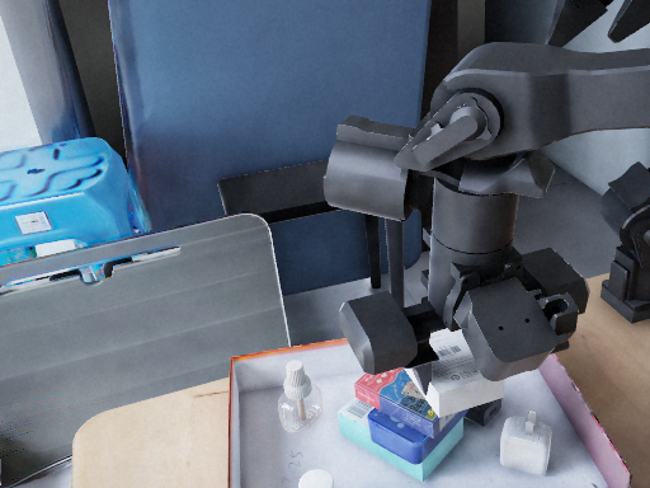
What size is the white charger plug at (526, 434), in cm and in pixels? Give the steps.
Real size ≈ 5.7 cm
Edges: (521, 471), (530, 411)
Apparent size = √((530 − 521)² + (471 − 411)²) = 61 px
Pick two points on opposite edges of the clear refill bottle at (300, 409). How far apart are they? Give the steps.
Real size ≈ 4.5 cm
Edges: (280, 417), (322, 401)
Apparent size = √((322 − 280)² + (417 − 401)²) = 45 px
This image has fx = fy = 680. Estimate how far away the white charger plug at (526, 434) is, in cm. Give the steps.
Depth = focal length × real size / apparent size = 680 × 5.7 / 61 = 63.5 cm
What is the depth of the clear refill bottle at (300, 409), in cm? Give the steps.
Depth = focal length × real size / apparent size = 680 × 4.5 / 45 = 68.0 cm
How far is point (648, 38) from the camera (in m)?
1.562
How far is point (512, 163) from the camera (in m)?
0.432
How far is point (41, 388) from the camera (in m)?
1.137
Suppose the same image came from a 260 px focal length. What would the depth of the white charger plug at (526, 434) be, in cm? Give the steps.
Depth = focal length × real size / apparent size = 260 × 5.7 / 61 = 24.3 cm
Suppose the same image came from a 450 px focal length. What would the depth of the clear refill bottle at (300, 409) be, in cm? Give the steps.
Depth = focal length × real size / apparent size = 450 × 4.5 / 45 = 45.0 cm
